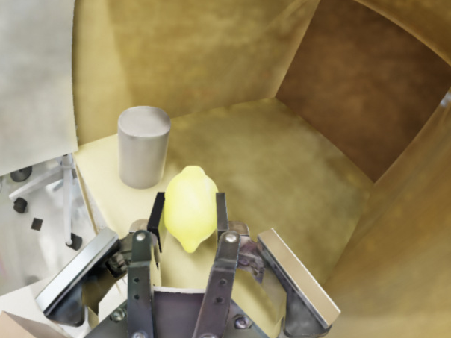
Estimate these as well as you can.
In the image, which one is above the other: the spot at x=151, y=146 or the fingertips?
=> The spot at x=151, y=146.
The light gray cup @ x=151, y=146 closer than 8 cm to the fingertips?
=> Yes.
